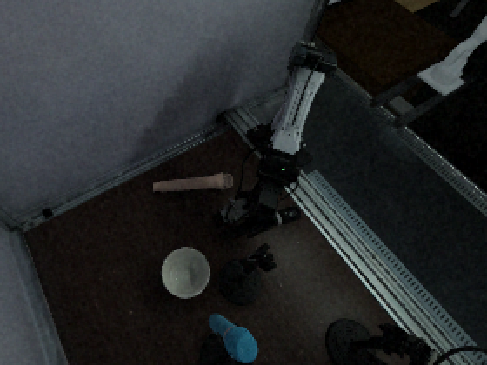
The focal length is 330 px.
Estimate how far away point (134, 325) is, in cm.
78.8
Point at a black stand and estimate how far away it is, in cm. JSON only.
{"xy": [230, 278], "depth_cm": 84.0}
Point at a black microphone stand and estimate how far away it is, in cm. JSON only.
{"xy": [340, 336], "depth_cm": 78.0}
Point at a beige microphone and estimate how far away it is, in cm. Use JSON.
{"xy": [226, 181], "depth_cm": 96.5}
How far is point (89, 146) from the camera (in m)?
0.90
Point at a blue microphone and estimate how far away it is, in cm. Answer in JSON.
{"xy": [242, 345], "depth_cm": 49.9}
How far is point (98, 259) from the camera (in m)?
0.87
